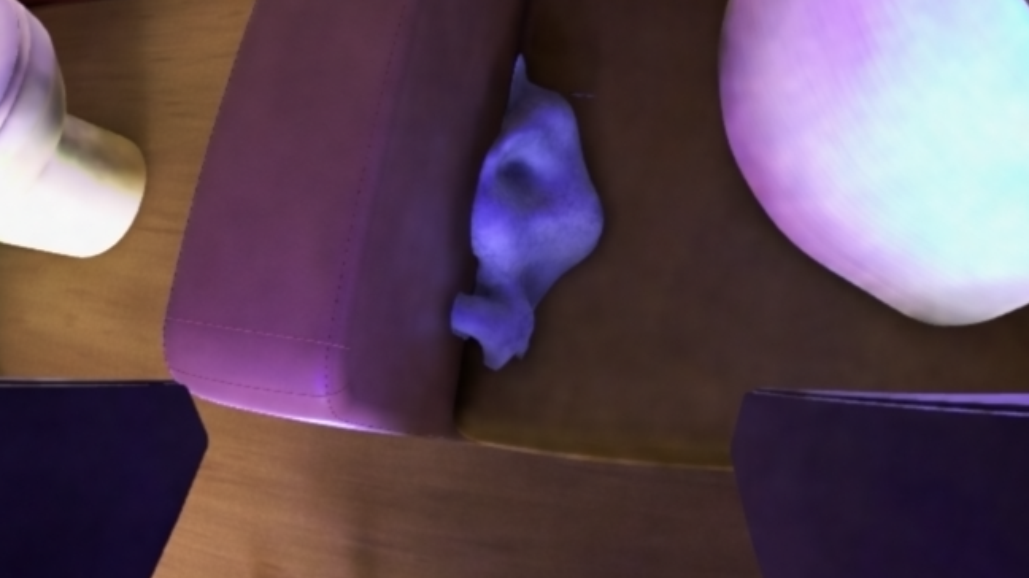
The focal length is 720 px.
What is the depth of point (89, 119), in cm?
119.2
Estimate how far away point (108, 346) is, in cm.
105.7
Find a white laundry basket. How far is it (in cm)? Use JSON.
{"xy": [969, 178], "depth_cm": 27.3}
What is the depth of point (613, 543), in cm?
90.7
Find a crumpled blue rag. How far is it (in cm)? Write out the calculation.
Position in the image: (523, 169)
Opposite edges: (499, 368), (566, 100)
Size in pixels = √((566 − 499)² + (368 − 100)²) = 276 px
Actual size ≈ 19.9 cm
Distance = focal length × actual size / size in pixels = 720 × 19.9 / 276 = 51.9 cm
